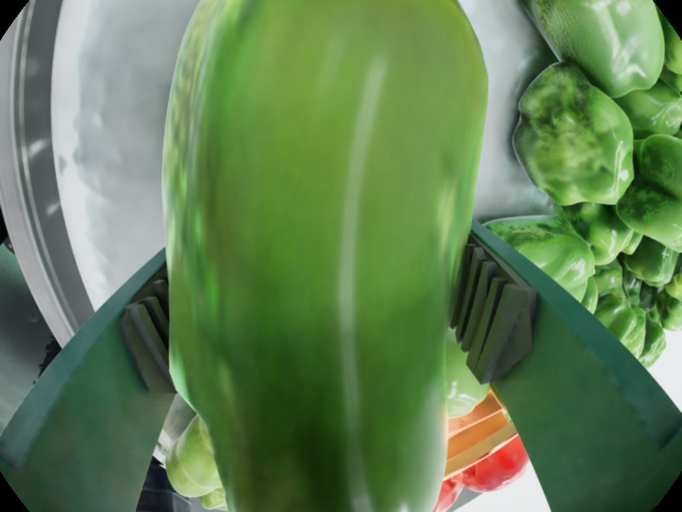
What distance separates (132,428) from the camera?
3.1cm

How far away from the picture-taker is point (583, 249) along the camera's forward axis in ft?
0.463

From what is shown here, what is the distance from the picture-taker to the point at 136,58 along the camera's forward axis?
0.064 meters

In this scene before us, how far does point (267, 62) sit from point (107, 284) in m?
0.151

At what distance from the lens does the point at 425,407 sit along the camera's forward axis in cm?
3.9

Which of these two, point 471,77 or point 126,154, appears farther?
point 126,154

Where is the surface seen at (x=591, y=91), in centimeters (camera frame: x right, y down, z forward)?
(12.3, -8.0, 7.9)

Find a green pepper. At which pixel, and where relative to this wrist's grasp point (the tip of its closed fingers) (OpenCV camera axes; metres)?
[559, 151], offset (0.118, -0.053, 0.025)

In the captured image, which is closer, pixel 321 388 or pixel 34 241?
pixel 321 388

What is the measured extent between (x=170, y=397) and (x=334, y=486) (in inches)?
1.53

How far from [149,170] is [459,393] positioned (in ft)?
0.671

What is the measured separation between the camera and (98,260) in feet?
0.338

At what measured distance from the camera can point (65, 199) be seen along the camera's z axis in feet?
0.264

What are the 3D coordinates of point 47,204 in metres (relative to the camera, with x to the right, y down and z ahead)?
(-0.126, -0.022, 0.070)

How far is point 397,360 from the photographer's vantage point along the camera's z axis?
3.6cm

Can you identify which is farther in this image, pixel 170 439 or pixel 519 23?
pixel 170 439

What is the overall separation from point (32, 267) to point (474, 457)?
13.07 inches

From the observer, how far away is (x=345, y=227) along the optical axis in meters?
0.031
